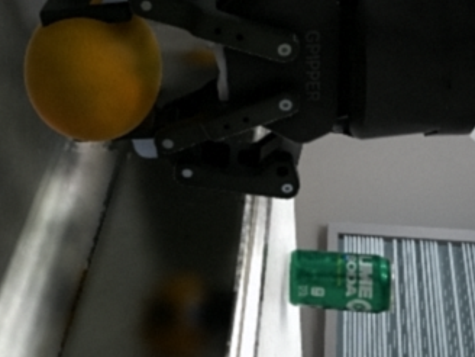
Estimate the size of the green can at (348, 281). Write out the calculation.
Physical size ≈ 10.6 cm
Edge pixels: (284, 277), (393, 285)
Apparent size = sqrt((393 - 284)^2 + (285 - 277)^2) = 109 px
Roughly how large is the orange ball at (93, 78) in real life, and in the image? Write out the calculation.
Physical size ≈ 5.7 cm
Edge pixels: (25, 84), (161, 74)
Apparent size = sqrt((161 - 25)^2 + (84 - 74)^2) = 136 px
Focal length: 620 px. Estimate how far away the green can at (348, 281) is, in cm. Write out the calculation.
Distance from the camera = focal length * physical size / apparent size = 620 * 10.6 / 109 = 60.3 cm
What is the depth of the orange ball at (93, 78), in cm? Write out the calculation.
Distance from the camera = focal length * physical size / apparent size = 620 * 5.7 / 136 = 26.0 cm
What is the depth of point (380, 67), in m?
0.22
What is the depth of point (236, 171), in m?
0.28
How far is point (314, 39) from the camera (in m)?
0.25
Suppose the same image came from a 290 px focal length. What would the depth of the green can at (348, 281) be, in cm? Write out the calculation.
Distance from the camera = focal length * physical size / apparent size = 290 * 10.6 / 109 = 28.2 cm
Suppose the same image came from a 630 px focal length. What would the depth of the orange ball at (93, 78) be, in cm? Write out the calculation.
Distance from the camera = focal length * physical size / apparent size = 630 * 5.7 / 136 = 26.4 cm
